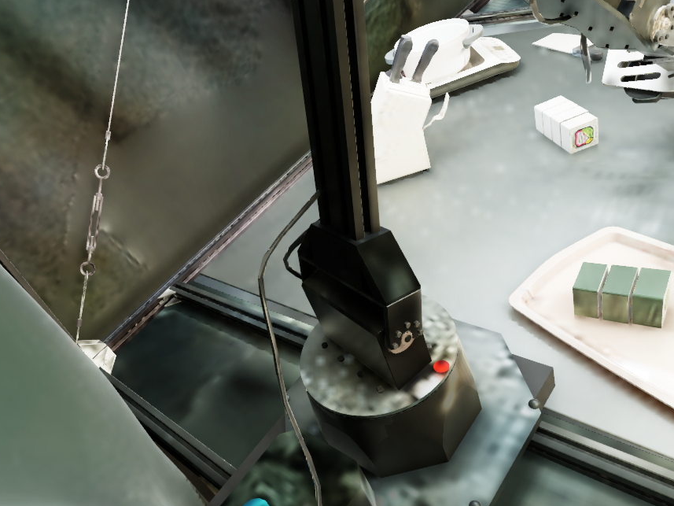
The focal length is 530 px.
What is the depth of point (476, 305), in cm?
54.8
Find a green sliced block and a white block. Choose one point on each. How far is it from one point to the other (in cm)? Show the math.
Green sliced block: pixel (655, 297), depth ~ 43.2 cm
White block: pixel (573, 141), depth ~ 66.5 cm
Gap across the image ~ 19.5 cm
Depth gap = 66.5 - 43.2 = 23.3 cm
Total distance = sqrt(gap across the image**2 + depth gap**2) = sqrt(19.5**2 + 23.3**2) = 30.4 cm
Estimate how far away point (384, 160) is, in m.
0.759
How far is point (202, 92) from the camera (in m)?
0.759
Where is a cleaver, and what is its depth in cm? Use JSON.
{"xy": [557, 43], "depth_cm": 91.1}
